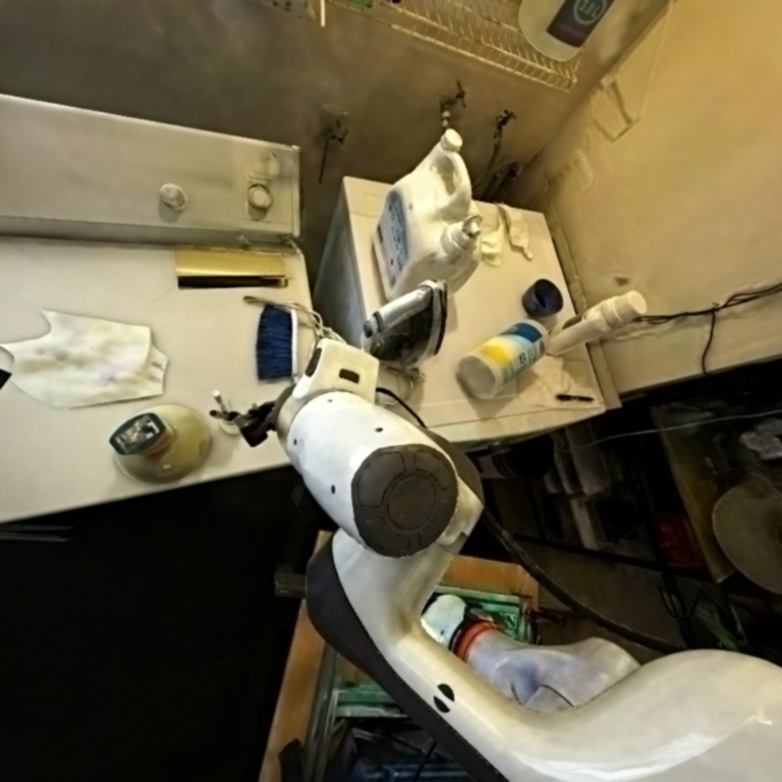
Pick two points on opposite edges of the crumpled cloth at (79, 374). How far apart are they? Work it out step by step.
Physical size ≈ 16.0 cm
Edges: (75, 406), (89, 317)
Size in pixels = sqrt((89 - 75)^2 + (406 - 317)^2) = 90 px
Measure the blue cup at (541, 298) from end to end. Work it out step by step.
Physical size ≈ 11.5 cm
Edges: (523, 308), (559, 290)
Size in pixels = sqrt((559 - 523)^2 + (308 - 290)^2) = 40 px
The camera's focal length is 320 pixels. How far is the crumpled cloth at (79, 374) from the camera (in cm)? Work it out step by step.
Depth = focal length * physical size / size in pixels = 320 * 16.0 / 90 = 56.9 cm
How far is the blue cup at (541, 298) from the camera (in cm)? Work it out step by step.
Depth = focal length * physical size / size in pixels = 320 * 11.5 / 40 = 92.0 cm
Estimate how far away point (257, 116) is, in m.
0.853
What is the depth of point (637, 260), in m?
0.906
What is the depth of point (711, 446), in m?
1.173
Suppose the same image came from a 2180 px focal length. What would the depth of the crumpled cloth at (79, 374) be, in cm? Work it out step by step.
Depth = focal length * physical size / size in pixels = 2180 * 16.0 / 90 = 387.6 cm
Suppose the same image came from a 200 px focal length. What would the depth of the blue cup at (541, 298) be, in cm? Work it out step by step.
Depth = focal length * physical size / size in pixels = 200 * 11.5 / 40 = 57.5 cm
